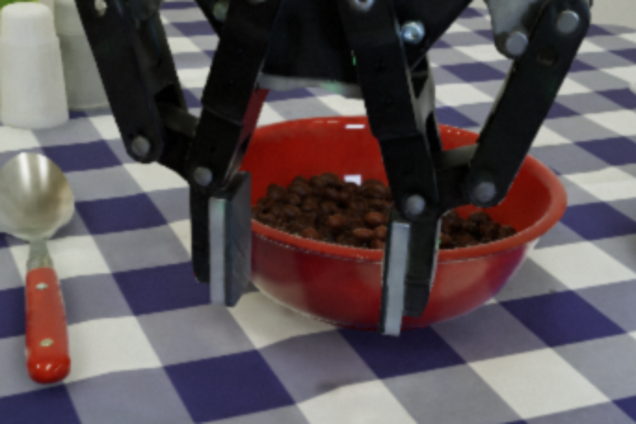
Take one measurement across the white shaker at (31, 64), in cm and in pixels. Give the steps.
True size: about 7.7 cm
Opposite edges: (28, 2), (35, 129)
Size in pixels = sqrt((35 - 28)^2 + (129 - 2)^2) = 127 px
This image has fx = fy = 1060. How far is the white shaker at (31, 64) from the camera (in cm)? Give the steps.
Depth = focal length * true size / size in pixels = 1060 * 7.7 / 127 = 64.3 cm
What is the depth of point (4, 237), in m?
0.532
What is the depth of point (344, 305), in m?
0.435
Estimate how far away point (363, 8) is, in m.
0.254
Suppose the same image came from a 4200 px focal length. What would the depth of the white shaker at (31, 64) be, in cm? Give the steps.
Depth = focal length * true size / size in pixels = 4200 * 7.7 / 127 = 254.6 cm
